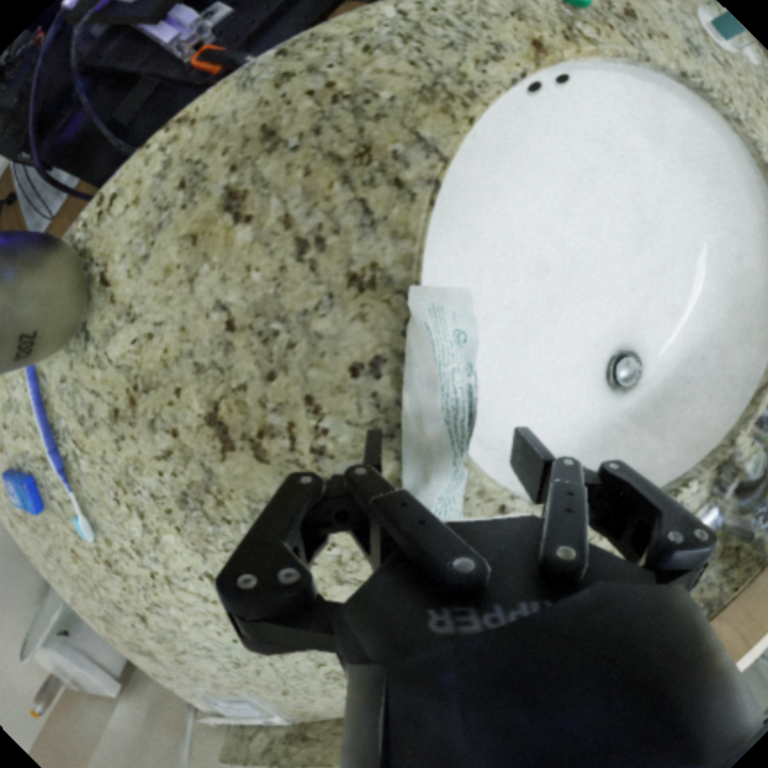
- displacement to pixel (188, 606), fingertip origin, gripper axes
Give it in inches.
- 8.2 inches to the left, then 7.3 inches down, then 0.7 inches forward
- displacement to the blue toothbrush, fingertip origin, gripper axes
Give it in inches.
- 11.7 inches to the left, then 1.2 inches down, then 0.4 inches forward
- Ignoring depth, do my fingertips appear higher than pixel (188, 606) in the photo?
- yes
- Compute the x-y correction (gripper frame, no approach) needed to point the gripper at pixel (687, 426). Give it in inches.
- 11.7 inches to the right, then 1.8 inches down
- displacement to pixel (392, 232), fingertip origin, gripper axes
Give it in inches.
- 1.0 inches to the left, then 4.0 inches up, then 1.1 inches forward
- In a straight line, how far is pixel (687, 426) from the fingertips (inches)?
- 12.5 inches
